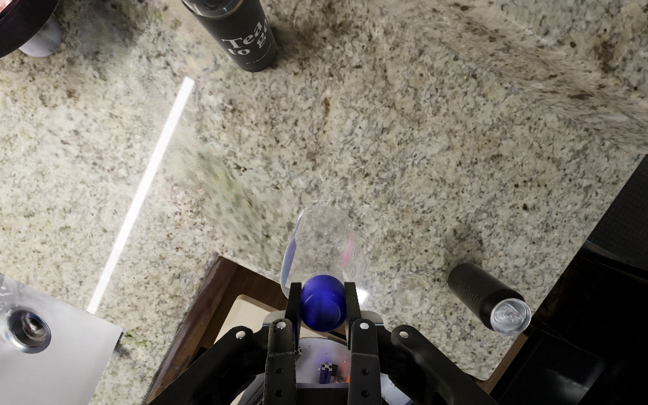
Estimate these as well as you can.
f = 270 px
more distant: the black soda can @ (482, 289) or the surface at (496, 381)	surface at (496, 381)
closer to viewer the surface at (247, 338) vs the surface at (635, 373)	surface at (247, 338)
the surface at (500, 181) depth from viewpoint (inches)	17.8
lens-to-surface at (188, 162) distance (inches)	17.4
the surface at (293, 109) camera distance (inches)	17.0
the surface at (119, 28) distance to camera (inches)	16.1
